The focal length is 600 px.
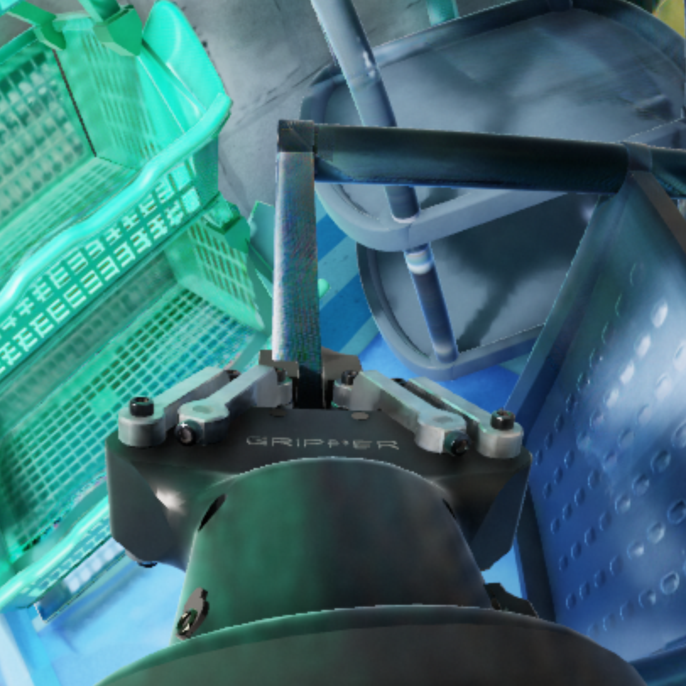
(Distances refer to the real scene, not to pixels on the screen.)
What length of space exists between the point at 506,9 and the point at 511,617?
751 mm

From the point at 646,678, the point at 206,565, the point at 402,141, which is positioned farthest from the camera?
the point at 402,141

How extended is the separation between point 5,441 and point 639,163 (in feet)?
2.73

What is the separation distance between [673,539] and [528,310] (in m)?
0.44

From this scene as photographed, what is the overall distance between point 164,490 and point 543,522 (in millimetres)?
386

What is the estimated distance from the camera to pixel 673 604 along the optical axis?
251 mm

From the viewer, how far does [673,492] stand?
26.3cm

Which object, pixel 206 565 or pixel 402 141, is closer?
pixel 206 565

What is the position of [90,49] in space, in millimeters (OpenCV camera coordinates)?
(-262, -300, 526)

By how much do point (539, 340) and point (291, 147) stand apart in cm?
24.4

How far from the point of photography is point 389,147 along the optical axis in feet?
0.91

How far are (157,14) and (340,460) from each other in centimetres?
47.7

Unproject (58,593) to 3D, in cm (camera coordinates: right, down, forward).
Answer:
(-33.0, 31.8, 62.7)

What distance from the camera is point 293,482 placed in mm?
90

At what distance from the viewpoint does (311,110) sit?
2.055ft

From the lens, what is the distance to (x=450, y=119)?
57.3 centimetres

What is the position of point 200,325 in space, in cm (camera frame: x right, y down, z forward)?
(-19.2, -2.2, 78.9)

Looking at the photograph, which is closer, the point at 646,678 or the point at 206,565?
the point at 206,565

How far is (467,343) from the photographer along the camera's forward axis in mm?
679

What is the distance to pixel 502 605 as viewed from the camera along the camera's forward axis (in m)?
0.07

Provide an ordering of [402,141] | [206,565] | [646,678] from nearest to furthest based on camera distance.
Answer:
[206,565] → [646,678] → [402,141]

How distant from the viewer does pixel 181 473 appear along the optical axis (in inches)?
4.36
